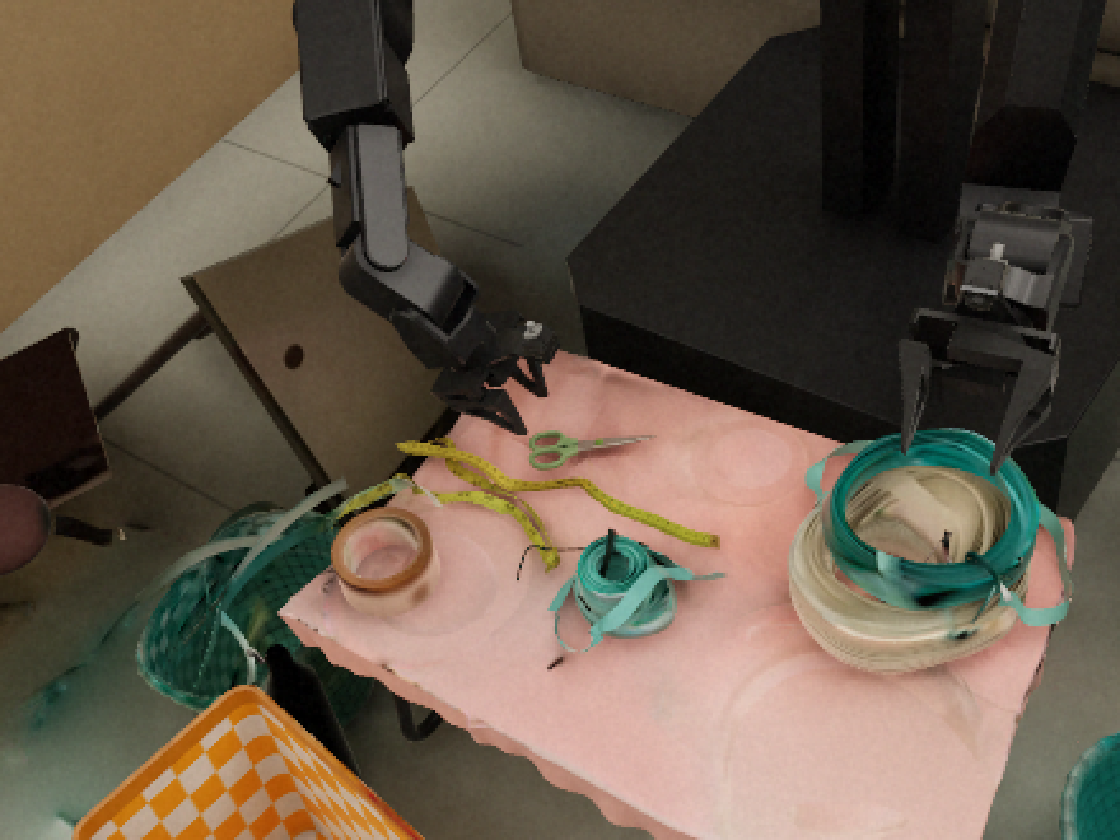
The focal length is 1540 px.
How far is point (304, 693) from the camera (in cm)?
158.2
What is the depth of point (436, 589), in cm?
152.0
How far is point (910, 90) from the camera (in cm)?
162.5
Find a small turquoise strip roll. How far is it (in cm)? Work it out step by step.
Location: (602, 581)
Edge pixels: (547, 610), (643, 542)
Size in pixels = sqrt((643 - 547)**2 + (610 - 542)**2) = 118 px
Actual size ~ 11.7 cm
Distance from the camera = focal length * actual size / size in pixels = 1540 * 11.7 / 118 = 152.7 cm
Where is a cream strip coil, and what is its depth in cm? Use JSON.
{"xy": [894, 637], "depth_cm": 129.1}
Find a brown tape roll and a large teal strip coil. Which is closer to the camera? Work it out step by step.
Brown tape roll: at (344, 551), depth ~ 152.5 cm
Large teal strip coil: at (1006, 561), depth ~ 127.6 cm
Compare the depths: 127.6 < 152.5
Closer: large teal strip coil
